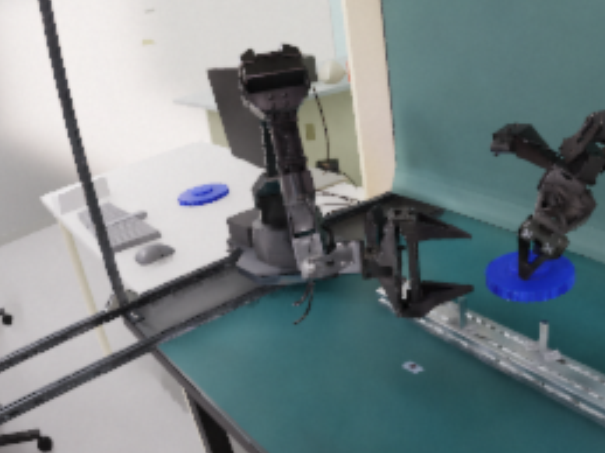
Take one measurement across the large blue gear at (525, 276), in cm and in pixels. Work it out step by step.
True span: about 11.9 cm
Edge pixels: (486, 272), (574, 282)
Apparent span = sqrt((574 - 486)^2 + (282 - 272)^2) = 89 px
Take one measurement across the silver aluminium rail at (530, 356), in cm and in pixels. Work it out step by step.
True span: about 9.1 cm
Edge pixels: (518, 380), (548, 323)
Apparent span = sqrt((548 - 518)^2 + (380 - 323)^2) = 64 px
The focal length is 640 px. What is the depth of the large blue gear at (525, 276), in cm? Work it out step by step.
Depth = focal length * true span / apparent span = 640 * 11.9 / 89 = 85.6 cm
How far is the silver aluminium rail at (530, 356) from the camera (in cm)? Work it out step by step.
Depth = focal length * true span / apparent span = 640 * 9.1 / 64 = 91.0 cm
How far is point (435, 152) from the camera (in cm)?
139.5
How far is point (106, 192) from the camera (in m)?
1.908
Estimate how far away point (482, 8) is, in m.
1.121
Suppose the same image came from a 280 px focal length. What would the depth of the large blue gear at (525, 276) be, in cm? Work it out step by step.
Depth = focal length * true span / apparent span = 280 * 11.9 / 89 = 37.4 cm
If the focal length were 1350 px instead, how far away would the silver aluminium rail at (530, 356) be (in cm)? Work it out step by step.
Depth = focal length * true span / apparent span = 1350 * 9.1 / 64 = 192.0 cm
